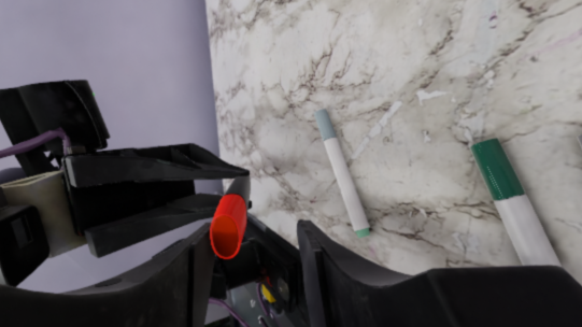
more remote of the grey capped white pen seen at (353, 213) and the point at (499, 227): grey capped white pen seen at (353, 213)
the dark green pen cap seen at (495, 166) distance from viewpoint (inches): 5.2
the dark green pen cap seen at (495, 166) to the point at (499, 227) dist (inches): 1.4
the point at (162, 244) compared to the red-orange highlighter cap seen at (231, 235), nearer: red-orange highlighter cap seen at (231, 235)
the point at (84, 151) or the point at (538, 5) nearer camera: point at (538, 5)
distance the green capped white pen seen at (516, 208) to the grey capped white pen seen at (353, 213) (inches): 4.3
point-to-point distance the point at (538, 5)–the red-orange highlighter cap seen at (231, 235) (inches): 6.9
